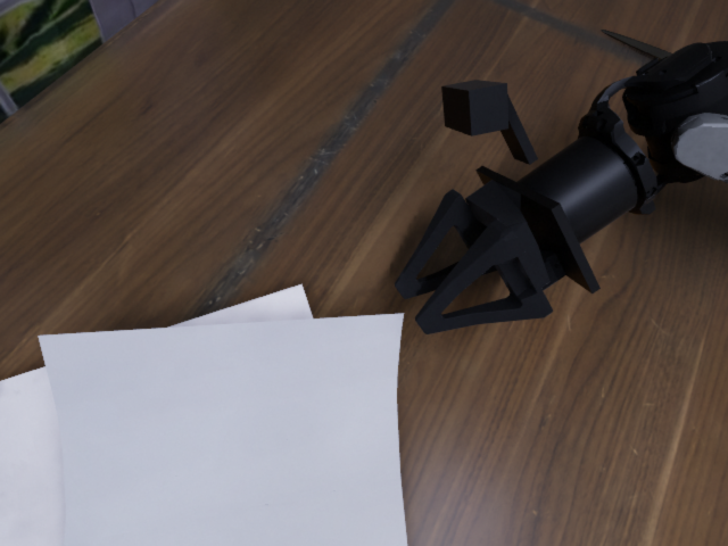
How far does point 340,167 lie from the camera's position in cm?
47.0

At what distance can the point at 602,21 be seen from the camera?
23.75 inches

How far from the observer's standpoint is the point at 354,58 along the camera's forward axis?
53.7 cm

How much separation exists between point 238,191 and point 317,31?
0.228 m

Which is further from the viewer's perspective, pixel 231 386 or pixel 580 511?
pixel 580 511

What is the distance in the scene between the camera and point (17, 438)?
326mm

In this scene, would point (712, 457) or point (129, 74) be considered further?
point (129, 74)

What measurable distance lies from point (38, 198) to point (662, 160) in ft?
1.589

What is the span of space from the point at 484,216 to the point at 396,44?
0.317 metres

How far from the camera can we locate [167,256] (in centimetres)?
41.3

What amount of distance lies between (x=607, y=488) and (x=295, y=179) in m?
0.353

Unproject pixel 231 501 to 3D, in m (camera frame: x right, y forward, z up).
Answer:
(-0.087, 0.329, -0.150)

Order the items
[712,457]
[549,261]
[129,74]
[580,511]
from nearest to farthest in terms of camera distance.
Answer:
1. [549,261]
2. [580,511]
3. [712,457]
4. [129,74]

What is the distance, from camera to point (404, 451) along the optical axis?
1.181 feet

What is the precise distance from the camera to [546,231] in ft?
0.993

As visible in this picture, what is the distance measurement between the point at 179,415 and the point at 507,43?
1.689 feet

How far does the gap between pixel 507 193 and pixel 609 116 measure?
74 millimetres

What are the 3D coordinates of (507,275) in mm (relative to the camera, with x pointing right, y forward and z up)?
(86, 301, -2)

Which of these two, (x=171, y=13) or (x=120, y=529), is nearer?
(x=120, y=529)

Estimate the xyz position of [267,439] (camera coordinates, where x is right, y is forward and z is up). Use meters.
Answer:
(-0.065, 0.337, -0.112)

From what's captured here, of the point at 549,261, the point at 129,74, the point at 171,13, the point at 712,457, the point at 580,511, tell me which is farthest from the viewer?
the point at 171,13

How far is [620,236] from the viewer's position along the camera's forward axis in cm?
46.2

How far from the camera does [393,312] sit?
0.408 metres
